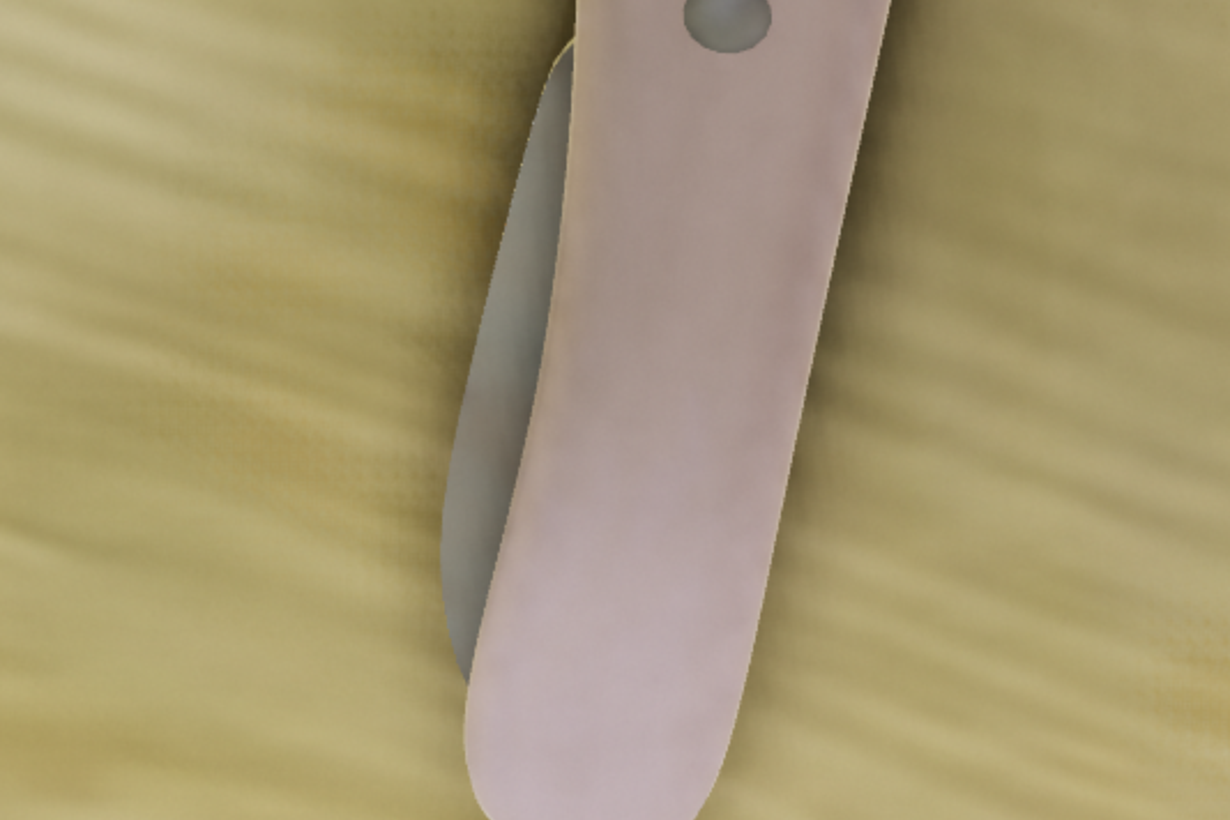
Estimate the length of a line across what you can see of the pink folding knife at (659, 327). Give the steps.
True size: about 2.3 cm
Edges: (488, 291), (812, 360)
Apparent size = sqrt((812 - 488)^2 + (360 - 291)^2) = 331 px
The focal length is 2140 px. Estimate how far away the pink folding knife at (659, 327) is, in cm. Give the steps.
Distance = focal length * true size / apparent size = 2140 * 2.3 / 331 = 14.9 cm
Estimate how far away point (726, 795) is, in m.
0.185
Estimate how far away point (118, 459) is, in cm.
16.7
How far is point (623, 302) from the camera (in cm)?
14.4
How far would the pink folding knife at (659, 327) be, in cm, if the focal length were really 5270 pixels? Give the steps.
Distance = focal length * true size / apparent size = 5270 * 2.3 / 331 = 36.6 cm
